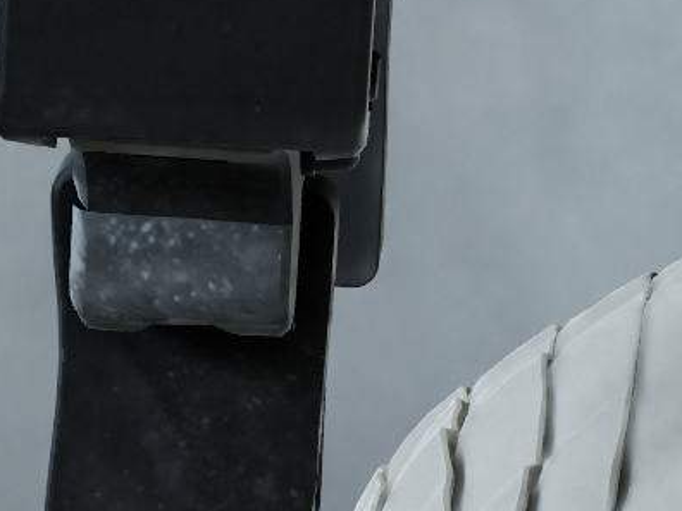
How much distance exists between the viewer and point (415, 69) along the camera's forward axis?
1.080 m

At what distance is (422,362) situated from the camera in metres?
1.087

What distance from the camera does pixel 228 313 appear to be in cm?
49.2

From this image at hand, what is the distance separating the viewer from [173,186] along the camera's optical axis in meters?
0.487

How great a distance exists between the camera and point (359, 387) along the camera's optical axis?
3.565 feet

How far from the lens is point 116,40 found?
470mm

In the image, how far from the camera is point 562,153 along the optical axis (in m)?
1.085

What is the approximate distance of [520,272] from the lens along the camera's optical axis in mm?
1087

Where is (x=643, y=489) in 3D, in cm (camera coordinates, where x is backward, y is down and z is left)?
(-60.7, 2.1, -2.8)

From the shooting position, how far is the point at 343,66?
0.470 metres

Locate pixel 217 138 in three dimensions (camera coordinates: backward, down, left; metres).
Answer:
(-0.473, -0.008, 0.009)
